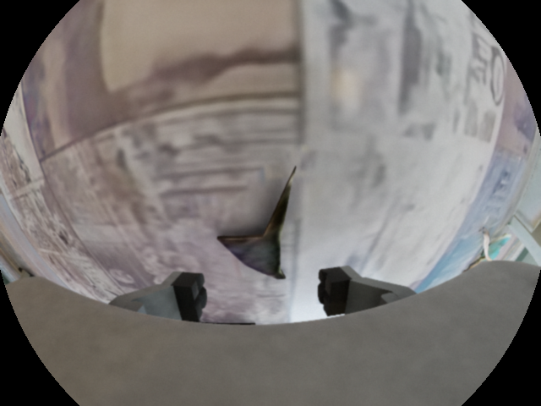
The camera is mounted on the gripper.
In this image, the depth of the dark angular scrap at pixel [260, 249] is roughly 4.0 inches.
In this image, the depth of the point at [426, 291] is roughly 1.5 inches.
In this image, the depth of the point at [176, 361] is roughly 0.9 inches.
In this image, the depth of the point at [380, 382] is roughly 0.6 inches.
